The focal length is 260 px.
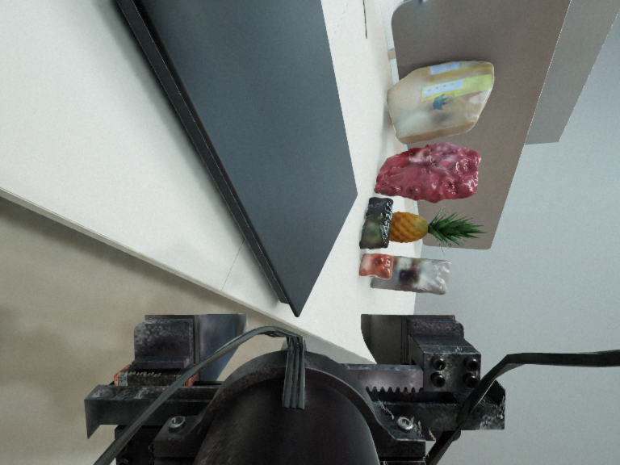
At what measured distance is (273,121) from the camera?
0.225 m

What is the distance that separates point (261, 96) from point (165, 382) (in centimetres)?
20.3

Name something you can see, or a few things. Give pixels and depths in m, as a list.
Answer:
- grey packet [426,277]: 0.576 m
- dark snack bag [376,209]: 0.552 m
- bumpy red block [438,175]: 0.549 m
- laptop [264,70]: 0.212 m
- pineapple [407,230]: 0.583 m

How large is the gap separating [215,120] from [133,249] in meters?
0.098

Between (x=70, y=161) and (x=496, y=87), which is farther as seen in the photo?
(x=496, y=87)

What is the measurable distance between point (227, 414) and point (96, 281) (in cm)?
93.3

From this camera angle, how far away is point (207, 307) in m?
1.125

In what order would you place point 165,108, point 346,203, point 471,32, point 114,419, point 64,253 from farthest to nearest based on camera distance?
point 64,253
point 471,32
point 346,203
point 165,108
point 114,419

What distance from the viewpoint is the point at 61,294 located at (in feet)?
2.304

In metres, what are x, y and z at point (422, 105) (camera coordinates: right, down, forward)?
(0.262, -0.296, 0.597)

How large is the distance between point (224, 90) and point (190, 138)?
0.044 meters

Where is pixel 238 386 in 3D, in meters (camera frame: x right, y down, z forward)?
(-0.023, 0.050, 0.083)

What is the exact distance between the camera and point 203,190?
20.4 centimetres

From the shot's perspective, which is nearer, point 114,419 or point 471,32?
point 114,419

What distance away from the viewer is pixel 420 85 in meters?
0.616

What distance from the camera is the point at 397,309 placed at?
996mm

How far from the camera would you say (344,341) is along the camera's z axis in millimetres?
502

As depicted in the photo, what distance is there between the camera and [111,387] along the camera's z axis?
0.112 m
